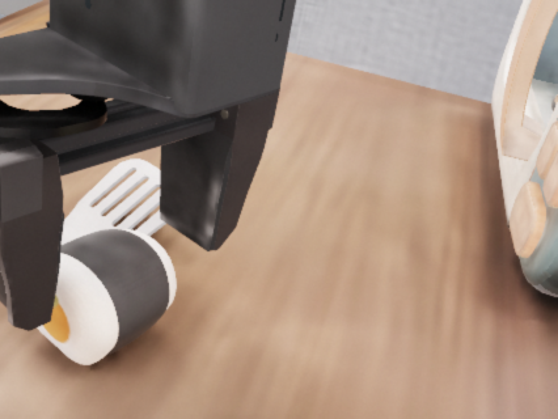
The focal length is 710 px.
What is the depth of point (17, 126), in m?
0.133
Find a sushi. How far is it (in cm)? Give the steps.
Pixel: (104, 312)
Edge pixels: (51, 341), (153, 239)
Size in the image = √((153 - 51)² + (341 - 239)²) = 144 px
Actual size ≈ 3.8 cm
Distance = focal length × actual size / size in the image = 710 × 3.8 / 144 = 18.7 cm
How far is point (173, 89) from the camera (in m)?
0.131
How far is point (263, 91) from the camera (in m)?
0.144
